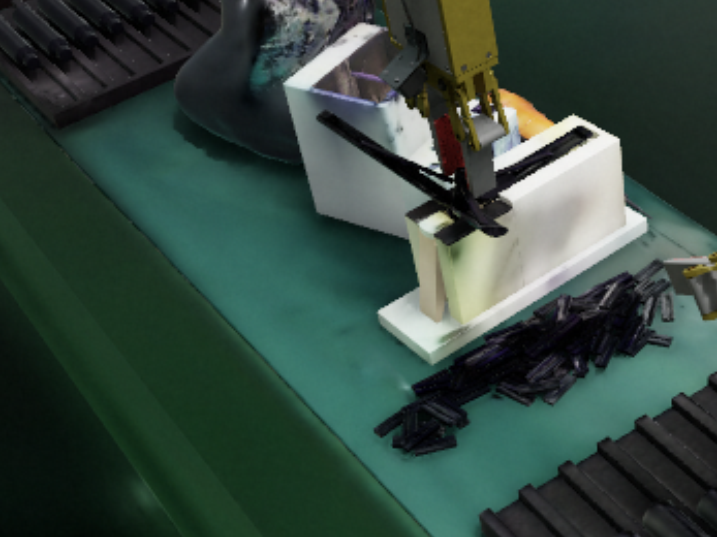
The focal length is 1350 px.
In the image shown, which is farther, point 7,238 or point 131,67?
point 131,67

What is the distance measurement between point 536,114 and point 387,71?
0.340 m

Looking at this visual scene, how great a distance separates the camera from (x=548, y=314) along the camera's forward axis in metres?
1.148

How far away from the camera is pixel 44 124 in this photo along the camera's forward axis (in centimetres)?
157.5

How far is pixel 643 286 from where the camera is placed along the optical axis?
1148 millimetres

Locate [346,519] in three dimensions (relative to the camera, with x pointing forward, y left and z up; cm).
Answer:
(101.6, 0.9, -19.0)

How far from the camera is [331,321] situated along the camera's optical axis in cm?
119.9

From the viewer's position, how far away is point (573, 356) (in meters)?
1.088

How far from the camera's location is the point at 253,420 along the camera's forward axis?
112.3cm

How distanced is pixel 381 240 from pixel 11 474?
392 mm

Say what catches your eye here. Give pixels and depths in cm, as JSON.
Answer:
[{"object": "white jig block", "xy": [585, 186], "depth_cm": 114.9}]

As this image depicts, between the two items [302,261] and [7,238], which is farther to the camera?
[7,238]

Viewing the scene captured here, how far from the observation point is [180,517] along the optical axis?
3.453 feet

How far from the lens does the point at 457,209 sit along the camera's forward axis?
1.111 m

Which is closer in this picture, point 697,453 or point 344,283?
point 697,453

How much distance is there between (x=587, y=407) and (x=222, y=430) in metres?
0.302

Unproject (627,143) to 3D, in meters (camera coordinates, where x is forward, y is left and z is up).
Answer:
(2.637, -0.532, 0.248)

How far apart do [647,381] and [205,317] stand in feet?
1.364
